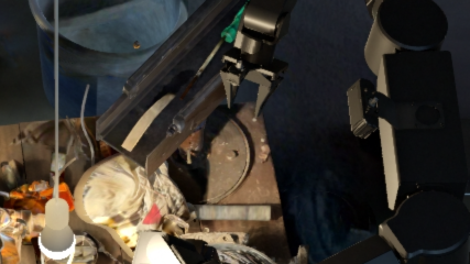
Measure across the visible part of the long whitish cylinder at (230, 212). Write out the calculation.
True size ≈ 13.6 cm
Edge pixels: (197, 212), (270, 213)
Size in the image = √((270 - 197)² + (213 - 212)²) = 73 px
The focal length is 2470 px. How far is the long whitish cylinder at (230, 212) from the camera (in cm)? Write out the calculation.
Depth = focal length · true size / size in the image = 2470 · 13.6 / 73 = 460.2 cm
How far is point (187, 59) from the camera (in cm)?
448.0
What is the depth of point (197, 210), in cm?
458.8
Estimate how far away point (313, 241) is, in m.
5.442
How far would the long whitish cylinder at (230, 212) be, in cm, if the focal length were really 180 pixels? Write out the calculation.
Depth = focal length · true size / size in the image = 180 · 13.6 / 73 = 33.5 cm
